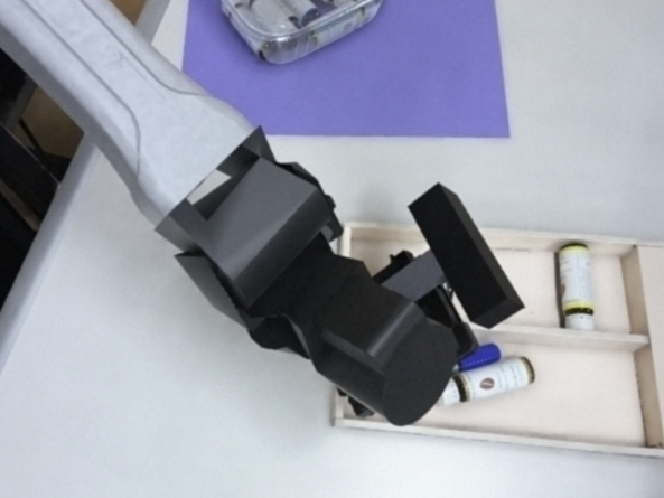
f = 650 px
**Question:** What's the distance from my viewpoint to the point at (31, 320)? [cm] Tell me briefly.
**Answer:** The depth is 56.0 cm.

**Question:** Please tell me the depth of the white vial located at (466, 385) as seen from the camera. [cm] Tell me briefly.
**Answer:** It's about 53.7 cm away.

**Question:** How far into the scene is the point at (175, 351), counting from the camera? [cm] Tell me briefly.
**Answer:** Approximately 55.8 cm.

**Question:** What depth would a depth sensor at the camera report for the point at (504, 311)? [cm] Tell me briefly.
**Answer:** The depth is 38.8 cm.

